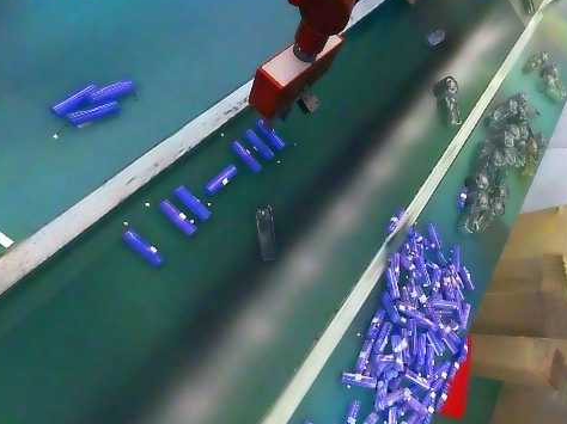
What's the depth of the blue cylinder at pixel <68, 106> in this frame in metres? Reply in plain English.
The z-distance from the camera to the blue cylinder at pixel <68, 106> is 0.552 m.
distance from camera to point <456, 400> in metres? Reply in plain English.
The distance between the camera and point <456, 400> comes out to 1.121 m.
Estimate how far from the lens point <346, 90> is. Measure in metres. Reply in plain English.
Point <346, 90> appears at a camera distance of 0.850 m.
How far back from the lens is point <30, 342> in metres? Reply in plain English.
From the lens, point <30, 342> is about 0.519 m away.
Now find how far the blue cylinder at pixel <68, 106> is from point <237, 290>. Measure in metres. Reply in plain English.
The direct distance between point <237, 290> and the blue cylinder at pixel <68, 106> works out to 0.369 m.
How much distance separates the camera from point <392, 307> in metres? Reply in plain English.
The distance between the lens and point <392, 307> is 0.722 m.
Tell me the distance from the viewpoint to point <538, 10>. Measure in metres. Reply in plain English.
From the lens, point <538, 10> is about 1.434 m away.
What's the distance to point <237, 290> from the camera position in metres? Reply in plain English.
In this image, the depth of point <237, 290> is roughly 0.643 m.
